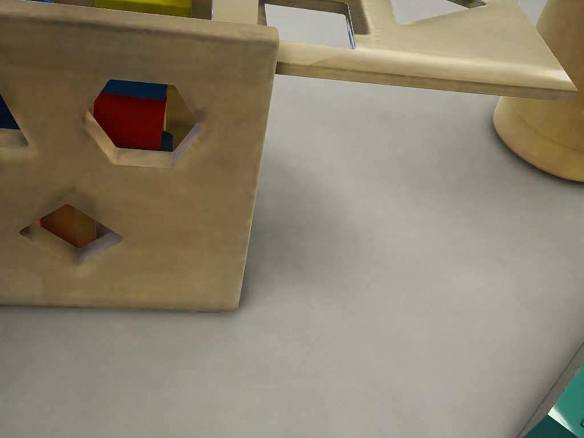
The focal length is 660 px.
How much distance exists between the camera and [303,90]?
1.464 feet

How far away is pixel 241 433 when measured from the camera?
10.39 inches

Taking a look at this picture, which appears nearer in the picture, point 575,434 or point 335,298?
point 575,434

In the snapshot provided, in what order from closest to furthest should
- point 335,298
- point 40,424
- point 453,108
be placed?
1. point 40,424
2. point 335,298
3. point 453,108

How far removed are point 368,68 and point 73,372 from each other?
0.17 meters

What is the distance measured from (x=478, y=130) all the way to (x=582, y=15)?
104 millimetres

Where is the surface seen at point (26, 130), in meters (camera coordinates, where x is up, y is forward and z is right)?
(0.030, 0.223, -0.090)

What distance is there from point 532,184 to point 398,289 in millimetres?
138

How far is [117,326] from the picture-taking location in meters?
0.29

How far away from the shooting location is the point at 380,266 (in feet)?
1.12

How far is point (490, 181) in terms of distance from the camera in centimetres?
40.8

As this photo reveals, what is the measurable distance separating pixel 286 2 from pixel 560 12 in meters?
0.20

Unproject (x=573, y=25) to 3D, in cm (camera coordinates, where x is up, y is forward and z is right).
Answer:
(10.8, 36.7, 15.7)

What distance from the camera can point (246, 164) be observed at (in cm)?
24.1

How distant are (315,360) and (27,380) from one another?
0.12m

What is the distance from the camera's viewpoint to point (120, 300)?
0.29 metres

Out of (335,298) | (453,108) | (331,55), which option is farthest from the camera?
(453,108)

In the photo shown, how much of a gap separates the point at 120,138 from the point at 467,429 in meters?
0.20

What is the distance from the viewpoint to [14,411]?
0.26m

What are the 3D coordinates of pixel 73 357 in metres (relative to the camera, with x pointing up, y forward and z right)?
(-0.058, 0.276, -0.092)

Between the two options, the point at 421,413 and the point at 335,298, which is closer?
the point at 421,413

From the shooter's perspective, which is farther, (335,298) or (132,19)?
(335,298)

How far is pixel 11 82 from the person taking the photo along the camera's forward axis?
21.0cm
